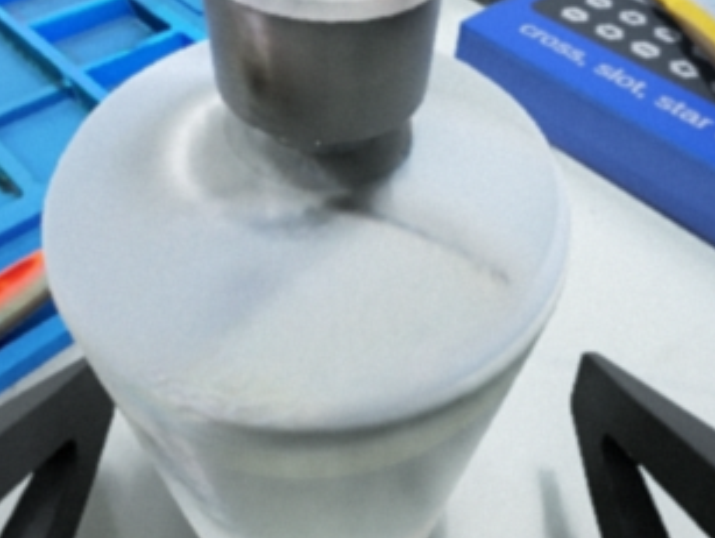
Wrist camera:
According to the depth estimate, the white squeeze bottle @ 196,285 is 5.1 centimeters from the camera.
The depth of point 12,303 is 14.5 centimeters.
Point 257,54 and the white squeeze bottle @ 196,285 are 2.0 centimeters apart.
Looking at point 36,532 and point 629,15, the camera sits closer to point 36,532.
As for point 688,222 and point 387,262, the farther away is point 688,222.
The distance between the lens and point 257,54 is 4.3 centimeters.
